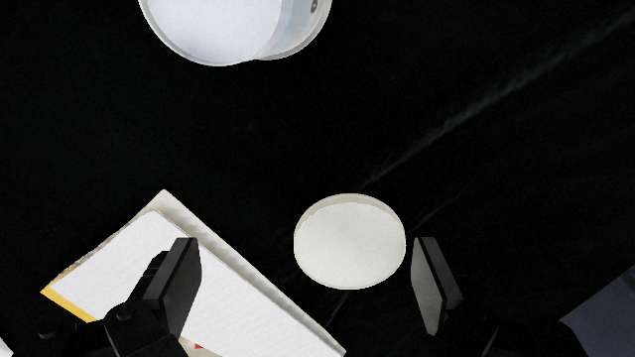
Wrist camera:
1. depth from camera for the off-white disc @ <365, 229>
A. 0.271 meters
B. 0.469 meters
A
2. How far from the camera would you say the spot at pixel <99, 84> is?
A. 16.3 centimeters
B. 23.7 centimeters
B
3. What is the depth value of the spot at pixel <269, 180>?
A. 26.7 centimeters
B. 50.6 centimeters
A
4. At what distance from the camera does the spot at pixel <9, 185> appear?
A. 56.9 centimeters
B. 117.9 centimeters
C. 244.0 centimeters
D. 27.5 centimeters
D
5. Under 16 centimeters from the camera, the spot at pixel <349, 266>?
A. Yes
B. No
B
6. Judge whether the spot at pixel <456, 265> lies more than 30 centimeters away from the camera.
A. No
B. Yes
A
